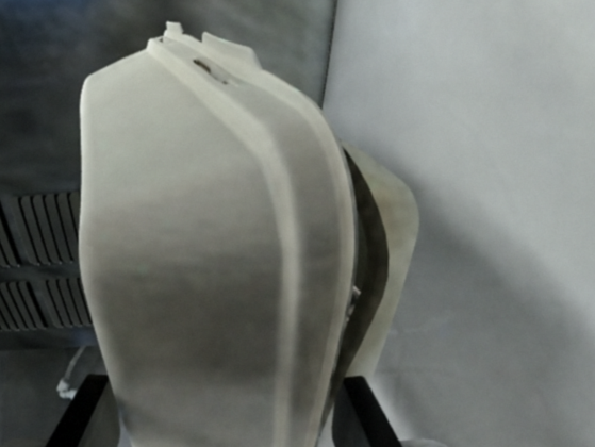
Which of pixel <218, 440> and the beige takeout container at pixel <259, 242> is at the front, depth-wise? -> the beige takeout container at pixel <259, 242>
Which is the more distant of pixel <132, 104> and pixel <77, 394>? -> pixel <132, 104>
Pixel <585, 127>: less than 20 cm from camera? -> yes
